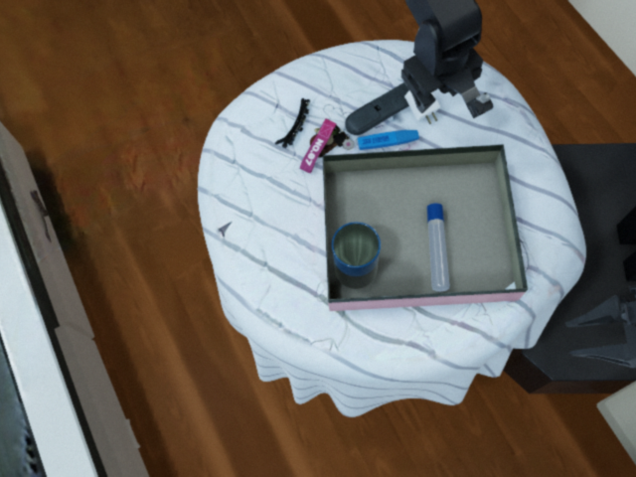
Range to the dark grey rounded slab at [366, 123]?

105.0 cm, roughly.

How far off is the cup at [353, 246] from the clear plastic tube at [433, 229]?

Around 12.8 cm.

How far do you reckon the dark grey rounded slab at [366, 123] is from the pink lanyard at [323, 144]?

Looks like 8.2 cm.

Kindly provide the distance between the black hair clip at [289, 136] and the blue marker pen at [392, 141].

17.3 cm or so.

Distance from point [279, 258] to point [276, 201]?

Roughly 10.2 cm.

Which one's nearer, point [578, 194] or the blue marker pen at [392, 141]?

The blue marker pen at [392, 141] is closer to the camera.

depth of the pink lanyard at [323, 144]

Close to 103.6 cm.

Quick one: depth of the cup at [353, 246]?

The cup at [353, 246] sits about 96.3 cm away.

